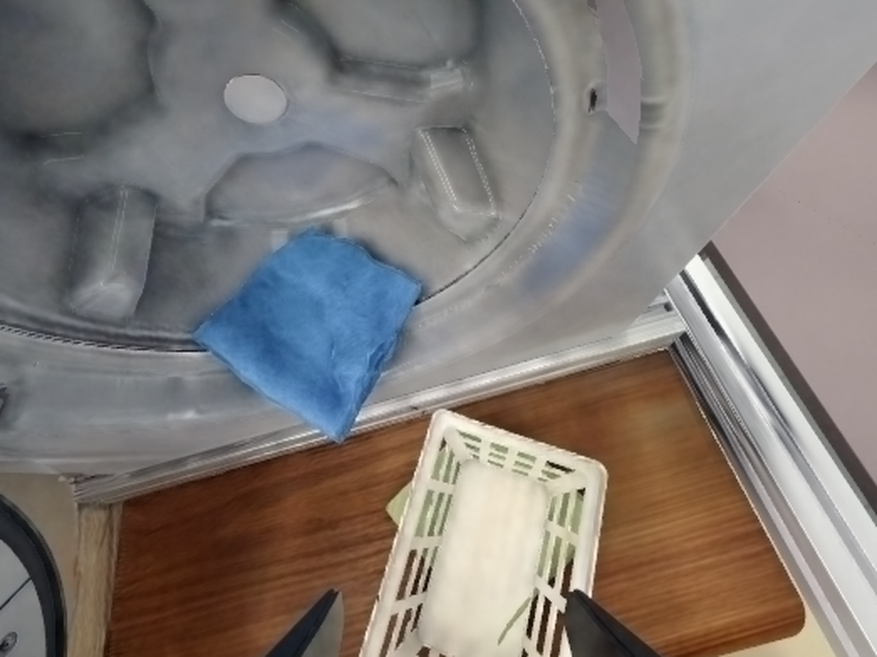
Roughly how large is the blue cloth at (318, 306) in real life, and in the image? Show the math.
True span ≈ 10.2 cm
Edges: (263, 395), (358, 245)
Apparent span = √((358 − 263)² + (395 − 245)²) = 178 px
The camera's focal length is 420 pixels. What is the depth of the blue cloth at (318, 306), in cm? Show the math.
Depth = focal length × true span ÷ apparent span = 420 × 10.2 ÷ 178 = 24.1 cm
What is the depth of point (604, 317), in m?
0.252
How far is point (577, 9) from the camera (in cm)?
10.5
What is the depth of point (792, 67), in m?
0.102
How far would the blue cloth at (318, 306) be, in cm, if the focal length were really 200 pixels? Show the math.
Depth = focal length × true span ÷ apparent span = 200 × 10.2 ÷ 178 = 11.5 cm
